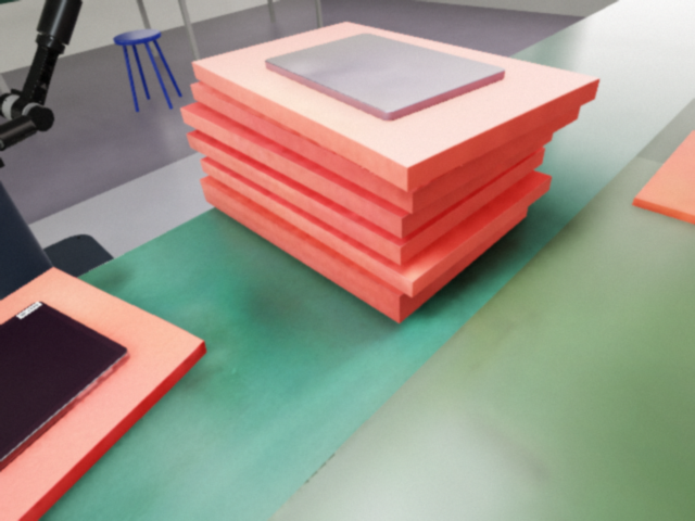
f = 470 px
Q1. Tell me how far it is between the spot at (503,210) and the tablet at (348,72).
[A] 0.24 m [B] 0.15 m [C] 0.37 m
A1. [A]

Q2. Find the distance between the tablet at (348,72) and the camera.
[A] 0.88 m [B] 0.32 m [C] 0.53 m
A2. [C]

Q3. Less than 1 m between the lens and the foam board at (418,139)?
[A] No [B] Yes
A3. [B]

